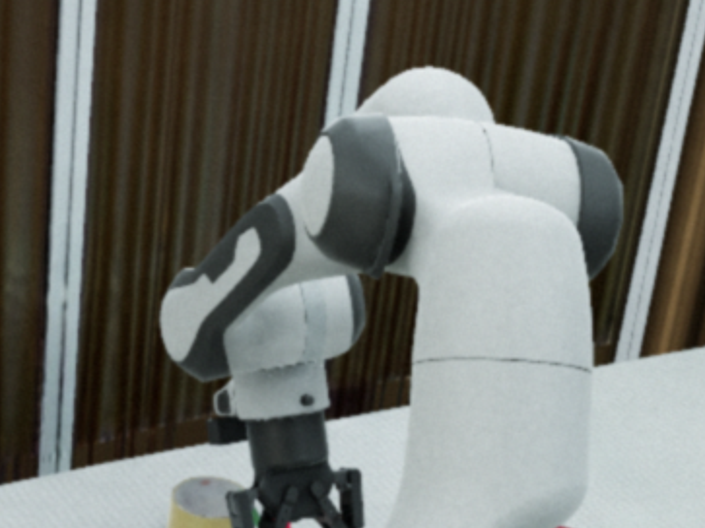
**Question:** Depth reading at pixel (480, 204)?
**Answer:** 1.03 meters

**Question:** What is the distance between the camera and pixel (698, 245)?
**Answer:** 2.44 meters

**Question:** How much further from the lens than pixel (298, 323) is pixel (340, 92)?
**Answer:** 0.66 meters

